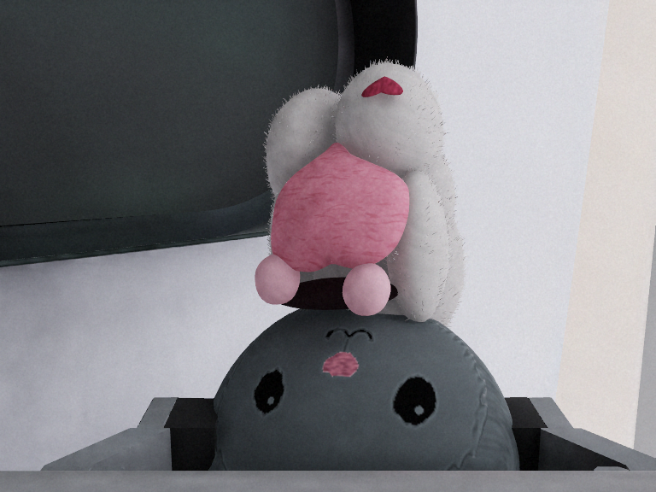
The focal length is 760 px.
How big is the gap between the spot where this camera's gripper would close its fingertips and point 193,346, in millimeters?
80

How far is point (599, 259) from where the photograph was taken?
0.430m

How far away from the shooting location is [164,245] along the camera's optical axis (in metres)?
0.188

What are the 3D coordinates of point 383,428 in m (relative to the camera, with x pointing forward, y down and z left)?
(0.130, 0.031, -0.009)

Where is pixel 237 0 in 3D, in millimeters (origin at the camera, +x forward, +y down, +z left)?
(242, -78, 28)

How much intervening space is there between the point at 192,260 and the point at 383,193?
10.7 cm

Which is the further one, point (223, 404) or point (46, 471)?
point (223, 404)

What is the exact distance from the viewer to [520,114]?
349 mm

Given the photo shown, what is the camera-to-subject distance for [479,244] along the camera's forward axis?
0.323 m

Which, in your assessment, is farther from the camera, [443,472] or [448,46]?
[448,46]

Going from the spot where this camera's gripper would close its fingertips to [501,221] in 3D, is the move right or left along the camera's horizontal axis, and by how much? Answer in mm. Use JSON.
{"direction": "right", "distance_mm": 71}

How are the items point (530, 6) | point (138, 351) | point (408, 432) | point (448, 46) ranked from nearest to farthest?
point (408, 432), point (138, 351), point (448, 46), point (530, 6)

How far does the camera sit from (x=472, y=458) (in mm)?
131

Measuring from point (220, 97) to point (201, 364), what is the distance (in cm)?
8.1

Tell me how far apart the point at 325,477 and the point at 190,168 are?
13.8 centimetres

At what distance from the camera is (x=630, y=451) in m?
0.131

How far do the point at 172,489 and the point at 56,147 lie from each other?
124mm

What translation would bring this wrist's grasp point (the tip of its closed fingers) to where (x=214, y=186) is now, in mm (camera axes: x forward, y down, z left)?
(70, -56, 39)

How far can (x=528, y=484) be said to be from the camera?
103 millimetres

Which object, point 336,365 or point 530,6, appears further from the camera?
point 530,6

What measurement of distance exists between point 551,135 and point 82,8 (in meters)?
0.235

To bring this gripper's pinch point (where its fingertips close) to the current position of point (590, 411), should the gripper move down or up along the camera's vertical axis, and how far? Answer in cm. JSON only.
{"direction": "down", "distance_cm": 5.1}

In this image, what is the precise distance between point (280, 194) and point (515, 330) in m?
0.218

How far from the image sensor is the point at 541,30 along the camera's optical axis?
365mm

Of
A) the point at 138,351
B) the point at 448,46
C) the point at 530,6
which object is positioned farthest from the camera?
the point at 530,6

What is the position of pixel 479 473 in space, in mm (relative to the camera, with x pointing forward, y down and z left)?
(108, 32, -21)

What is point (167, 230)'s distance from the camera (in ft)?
0.726
